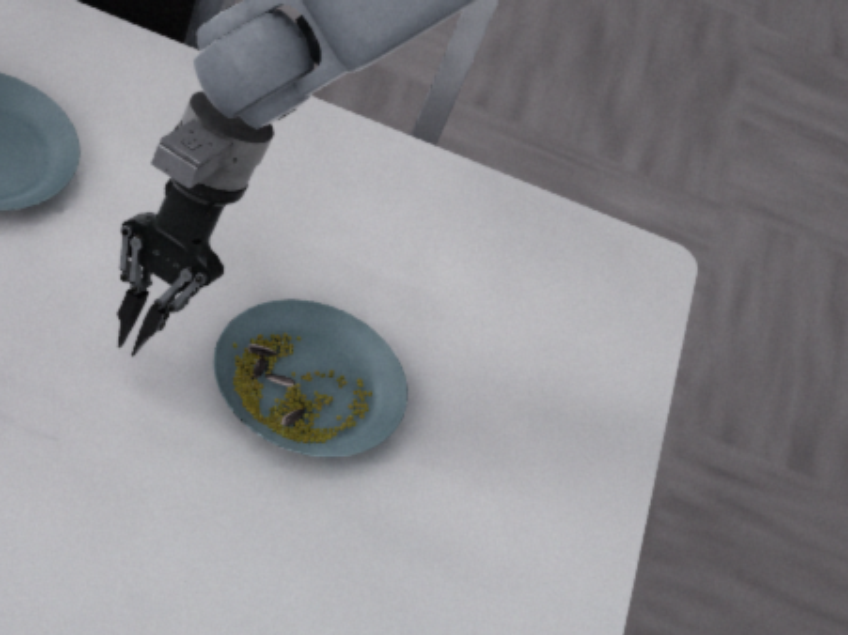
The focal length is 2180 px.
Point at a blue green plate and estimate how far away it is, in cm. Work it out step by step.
Location: (350, 339)
Edge pixels: (222, 334), (400, 423)
Apparent size = √((400 - 222)² + (423 - 334)²) = 199 px
Actual size ≈ 18.3 cm
Depth = focal length · actual size / apparent size = 2180 · 18.3 / 199 = 200.5 cm
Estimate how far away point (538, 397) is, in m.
2.122
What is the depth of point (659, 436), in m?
2.146
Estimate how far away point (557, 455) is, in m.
2.084
